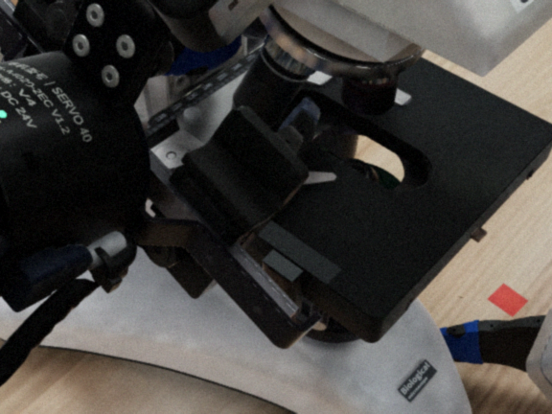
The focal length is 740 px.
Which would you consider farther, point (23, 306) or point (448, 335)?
point (448, 335)

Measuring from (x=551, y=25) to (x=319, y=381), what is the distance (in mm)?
486

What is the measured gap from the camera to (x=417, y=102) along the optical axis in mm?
346

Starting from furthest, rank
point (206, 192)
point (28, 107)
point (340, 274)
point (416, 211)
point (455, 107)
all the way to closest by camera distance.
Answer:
point (455, 107)
point (416, 211)
point (340, 274)
point (206, 192)
point (28, 107)

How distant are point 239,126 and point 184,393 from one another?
27.4 centimetres

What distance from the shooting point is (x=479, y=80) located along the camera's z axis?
65.7cm

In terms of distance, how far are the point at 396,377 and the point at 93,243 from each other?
0.802 feet

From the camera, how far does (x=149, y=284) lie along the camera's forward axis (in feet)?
1.422

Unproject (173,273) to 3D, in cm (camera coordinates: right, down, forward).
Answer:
(-3.4, 2.2, 24.3)

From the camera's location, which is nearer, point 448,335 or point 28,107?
point 28,107

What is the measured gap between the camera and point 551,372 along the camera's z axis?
309mm

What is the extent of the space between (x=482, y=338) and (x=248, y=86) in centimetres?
23.2

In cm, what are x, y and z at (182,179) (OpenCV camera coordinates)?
(-2.8, -0.8, 21.7)

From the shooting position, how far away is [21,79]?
18.1cm

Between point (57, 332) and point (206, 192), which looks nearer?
point (206, 192)

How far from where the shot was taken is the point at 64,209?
0.178m

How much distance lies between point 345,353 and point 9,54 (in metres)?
0.238

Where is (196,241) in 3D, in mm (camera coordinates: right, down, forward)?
(-23, 10, 215)

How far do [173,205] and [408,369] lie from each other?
0.224 m

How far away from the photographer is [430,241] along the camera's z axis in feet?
0.956

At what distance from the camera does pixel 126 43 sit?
17.9 cm

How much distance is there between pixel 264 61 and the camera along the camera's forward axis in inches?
11.14

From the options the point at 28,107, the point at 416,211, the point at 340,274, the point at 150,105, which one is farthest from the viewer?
the point at 150,105
